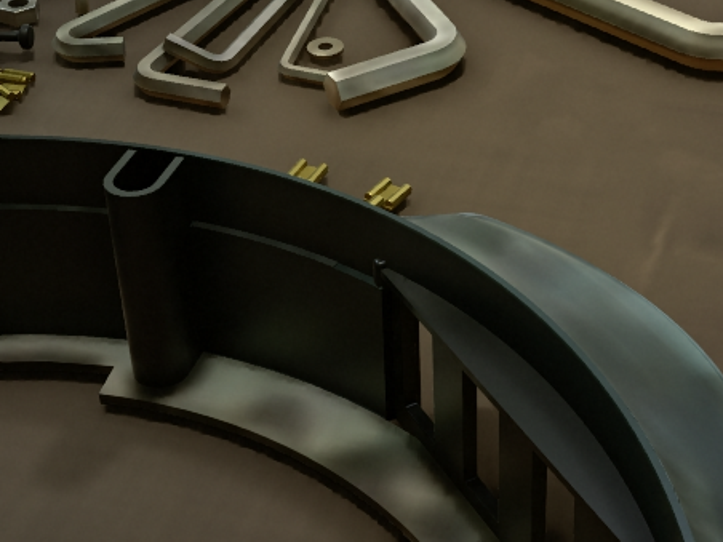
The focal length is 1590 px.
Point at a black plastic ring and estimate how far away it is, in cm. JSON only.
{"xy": [608, 382], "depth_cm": 21.9}
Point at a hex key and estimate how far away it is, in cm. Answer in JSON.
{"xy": [66, 43], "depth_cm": 38.2}
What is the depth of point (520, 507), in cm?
23.9
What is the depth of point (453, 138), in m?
0.359
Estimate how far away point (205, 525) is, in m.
0.257
